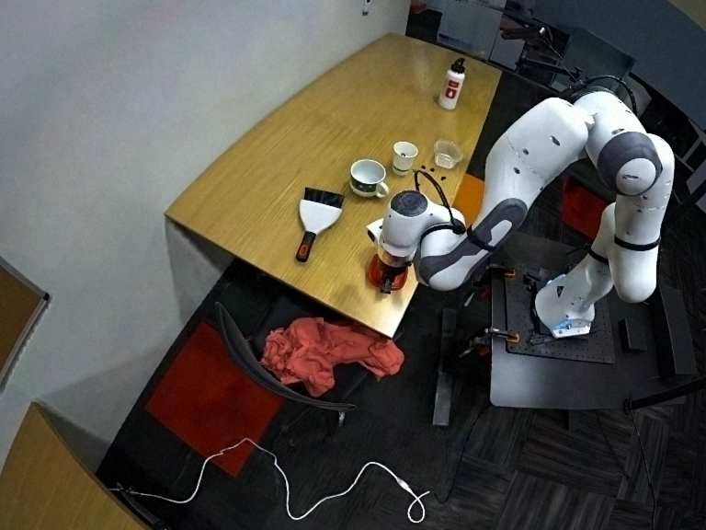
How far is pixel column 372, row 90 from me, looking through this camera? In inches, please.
About 58.7 inches from the camera.
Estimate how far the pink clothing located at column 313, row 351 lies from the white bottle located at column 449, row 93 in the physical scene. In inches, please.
Just about 52.7 inches.
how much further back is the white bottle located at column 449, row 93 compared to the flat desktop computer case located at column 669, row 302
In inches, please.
About 21.8 inches further away.
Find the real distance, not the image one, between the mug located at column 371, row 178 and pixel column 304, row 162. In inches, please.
That's roughly 10.6 inches.
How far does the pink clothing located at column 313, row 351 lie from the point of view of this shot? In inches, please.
37.6 inches.
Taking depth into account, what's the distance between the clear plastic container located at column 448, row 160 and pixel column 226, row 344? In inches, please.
They're about 39.4 inches apart.
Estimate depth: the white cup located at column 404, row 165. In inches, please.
Roughly 44.1 inches.
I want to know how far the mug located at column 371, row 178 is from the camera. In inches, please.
It's about 44.7 inches away.
